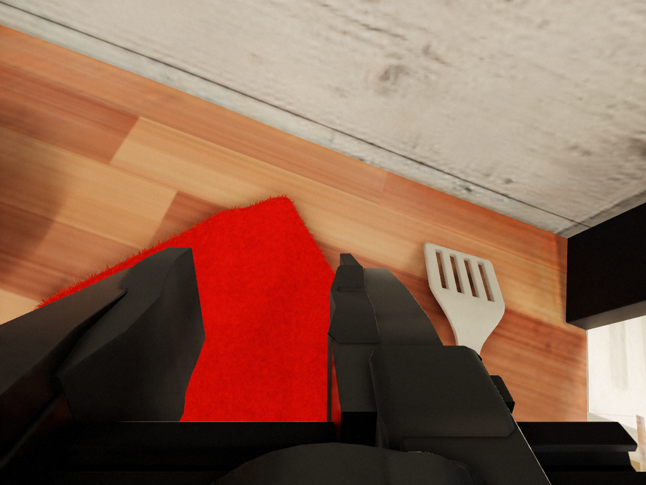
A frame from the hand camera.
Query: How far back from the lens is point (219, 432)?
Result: 44 mm
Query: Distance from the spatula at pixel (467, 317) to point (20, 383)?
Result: 139 mm
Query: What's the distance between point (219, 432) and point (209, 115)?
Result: 160 mm
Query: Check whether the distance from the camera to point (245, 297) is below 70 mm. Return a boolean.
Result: False
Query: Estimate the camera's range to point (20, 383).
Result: 38 mm
